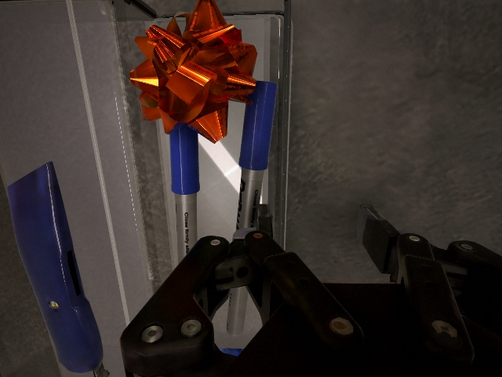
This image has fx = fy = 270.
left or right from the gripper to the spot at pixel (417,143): right
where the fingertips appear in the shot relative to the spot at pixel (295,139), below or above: below
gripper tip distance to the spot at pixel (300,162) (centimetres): 3.5
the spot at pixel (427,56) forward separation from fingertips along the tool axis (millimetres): 12
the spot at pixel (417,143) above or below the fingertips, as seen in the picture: above
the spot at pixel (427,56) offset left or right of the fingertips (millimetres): right by 58
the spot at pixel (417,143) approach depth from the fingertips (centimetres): 1.1
